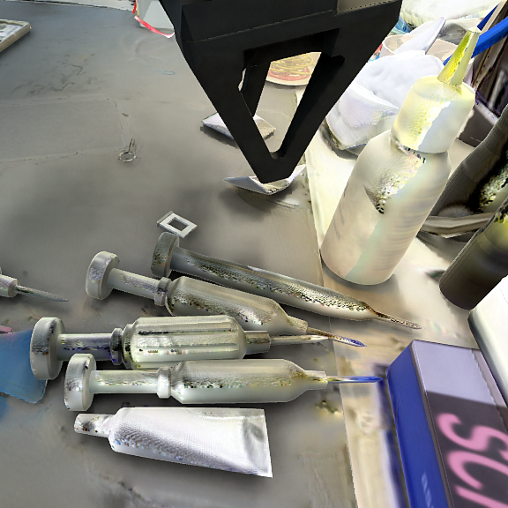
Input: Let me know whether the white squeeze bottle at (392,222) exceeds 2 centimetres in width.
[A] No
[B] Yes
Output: [B] Yes
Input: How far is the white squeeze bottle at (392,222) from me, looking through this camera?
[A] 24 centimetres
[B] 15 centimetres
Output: [B] 15 centimetres
